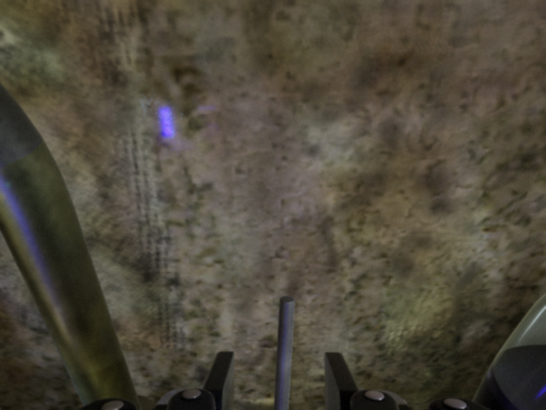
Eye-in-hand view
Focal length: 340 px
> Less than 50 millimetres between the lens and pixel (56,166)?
No.
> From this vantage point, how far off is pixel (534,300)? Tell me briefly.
240 millimetres.
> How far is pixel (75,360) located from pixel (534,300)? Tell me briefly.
Straight line: 282 millimetres.
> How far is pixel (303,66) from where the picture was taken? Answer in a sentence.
I'd say 151 millimetres.
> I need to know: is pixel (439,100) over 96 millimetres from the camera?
Yes.
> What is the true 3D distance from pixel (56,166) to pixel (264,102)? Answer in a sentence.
They're about 88 millimetres apart.
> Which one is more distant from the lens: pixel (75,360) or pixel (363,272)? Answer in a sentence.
Pixel (363,272) is the more distant one.
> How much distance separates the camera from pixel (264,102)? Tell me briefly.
Depth: 158 millimetres.
